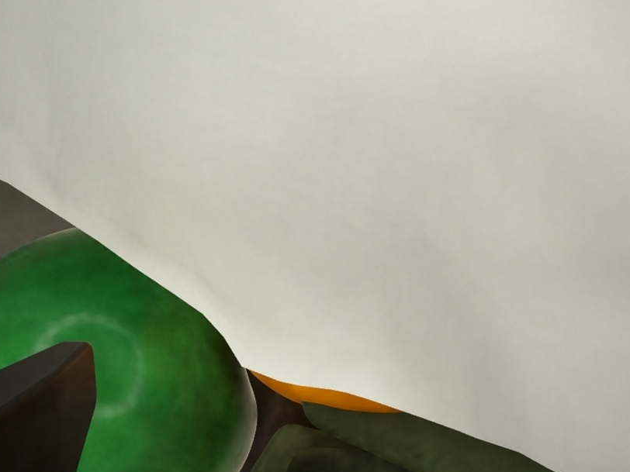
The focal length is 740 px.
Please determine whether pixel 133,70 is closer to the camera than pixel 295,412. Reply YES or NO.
YES
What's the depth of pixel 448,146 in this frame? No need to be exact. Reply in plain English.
The distance from the camera to pixel 448,146 is 8 cm.
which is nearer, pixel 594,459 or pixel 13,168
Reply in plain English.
When pixel 594,459 and pixel 13,168 are compared by distance to the camera, the closer is pixel 594,459.
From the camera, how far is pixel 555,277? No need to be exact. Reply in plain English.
Along the camera's viewing axis, pixel 555,277 is 8 cm out.
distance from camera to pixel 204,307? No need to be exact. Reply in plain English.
From where the picture was taken, pixel 204,307 is about 10 cm away.
